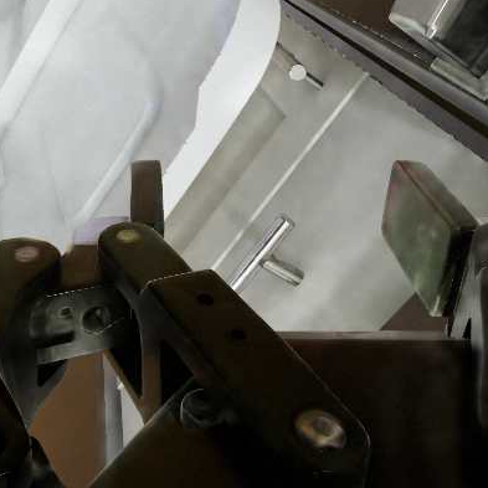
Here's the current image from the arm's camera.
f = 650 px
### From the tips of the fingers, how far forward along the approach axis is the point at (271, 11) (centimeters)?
13.4 cm

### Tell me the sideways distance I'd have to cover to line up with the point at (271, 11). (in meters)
0.022 m right

